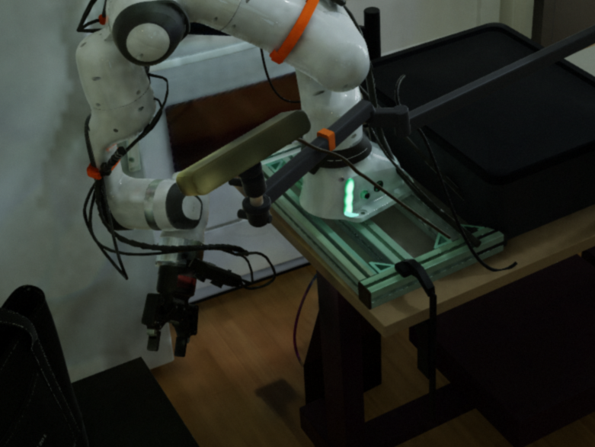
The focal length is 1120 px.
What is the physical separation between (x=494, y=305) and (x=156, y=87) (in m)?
0.998

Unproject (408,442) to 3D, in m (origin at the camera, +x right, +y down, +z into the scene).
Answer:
(0.269, 0.529, 2.713)

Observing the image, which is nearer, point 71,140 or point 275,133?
point 275,133

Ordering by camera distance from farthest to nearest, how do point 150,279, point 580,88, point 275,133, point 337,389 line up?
point 150,279
point 337,389
point 580,88
point 275,133

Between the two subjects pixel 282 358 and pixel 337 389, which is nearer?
pixel 337 389

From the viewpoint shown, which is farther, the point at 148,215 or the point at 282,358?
the point at 282,358

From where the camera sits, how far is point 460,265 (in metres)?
2.037

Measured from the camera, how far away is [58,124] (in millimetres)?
2444

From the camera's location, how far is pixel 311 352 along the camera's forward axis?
2714 mm

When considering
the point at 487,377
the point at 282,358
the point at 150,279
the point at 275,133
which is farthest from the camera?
the point at 282,358

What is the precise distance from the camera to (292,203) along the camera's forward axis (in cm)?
220.1

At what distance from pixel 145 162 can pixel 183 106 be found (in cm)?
17.9

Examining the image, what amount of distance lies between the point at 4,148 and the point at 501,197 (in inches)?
42.27

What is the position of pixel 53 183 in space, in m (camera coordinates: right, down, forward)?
(-0.541, -0.089, 2.511)

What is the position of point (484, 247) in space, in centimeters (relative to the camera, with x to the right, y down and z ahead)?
(34.1, 4.4, 204.7)

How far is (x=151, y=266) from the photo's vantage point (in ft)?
9.040

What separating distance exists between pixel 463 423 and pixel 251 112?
96.8cm

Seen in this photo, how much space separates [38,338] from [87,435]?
11.29 inches

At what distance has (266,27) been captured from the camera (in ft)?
6.096

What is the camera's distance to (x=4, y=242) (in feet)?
8.293

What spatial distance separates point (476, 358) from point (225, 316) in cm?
81.5

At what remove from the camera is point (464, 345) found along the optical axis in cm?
265.1

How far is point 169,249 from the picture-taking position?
6.732 ft
